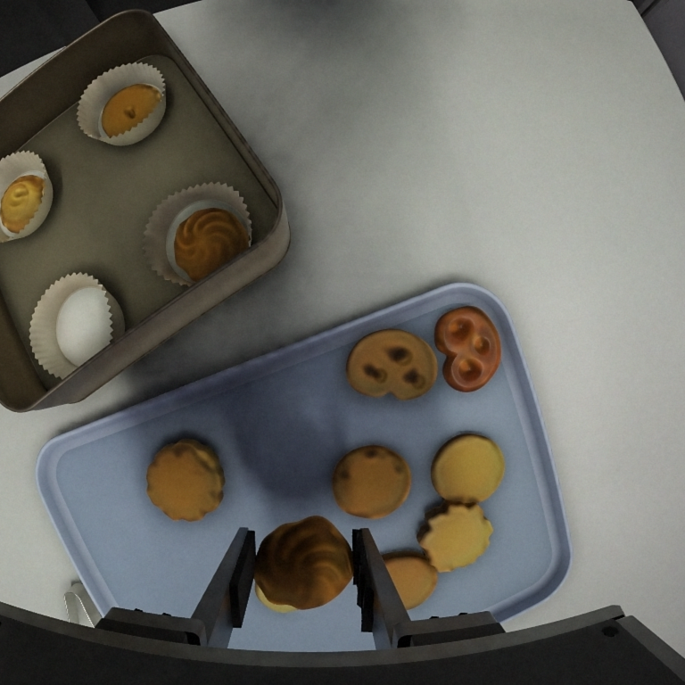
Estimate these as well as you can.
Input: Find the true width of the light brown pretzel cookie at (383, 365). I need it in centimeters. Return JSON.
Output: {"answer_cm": 3.4}
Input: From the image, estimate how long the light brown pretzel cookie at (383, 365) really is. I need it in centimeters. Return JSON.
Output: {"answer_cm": 4.9}
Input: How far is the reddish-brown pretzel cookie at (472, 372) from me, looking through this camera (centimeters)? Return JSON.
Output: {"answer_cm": 22.7}
